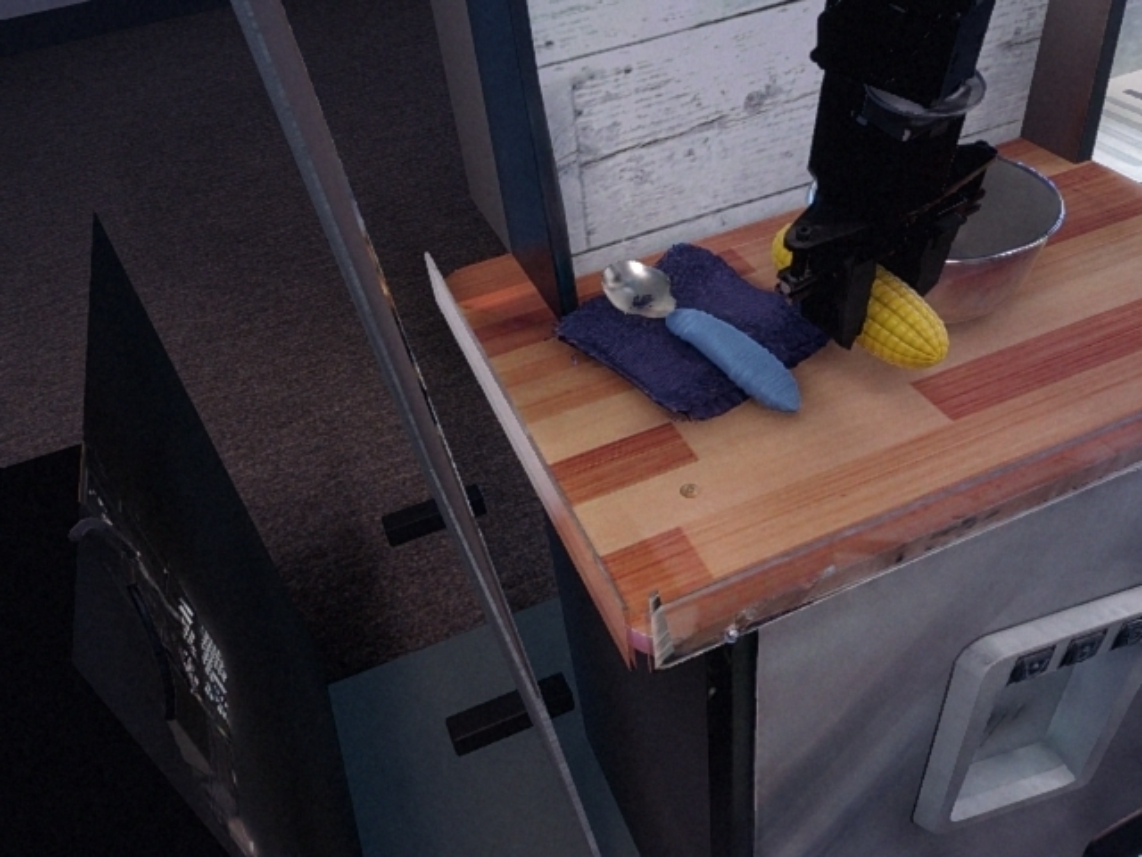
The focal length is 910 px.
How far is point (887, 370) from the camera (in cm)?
42.4
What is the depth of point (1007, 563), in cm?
39.5
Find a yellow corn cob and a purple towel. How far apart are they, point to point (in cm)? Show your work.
Yellow corn cob: at (905, 336), depth ≈ 36.0 cm
Purple towel: at (627, 352), depth ≈ 44.4 cm
Gap across the image ≈ 10.5 cm
Depth gap = 44.4 − 36.0 = 8.4 cm
Straight-line distance = √(gap across the image² + depth gap²) = √(10.5² + 8.4²) = 13.4 cm
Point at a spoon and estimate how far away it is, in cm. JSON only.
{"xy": [780, 397], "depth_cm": 40.4}
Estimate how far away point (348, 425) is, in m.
1.277
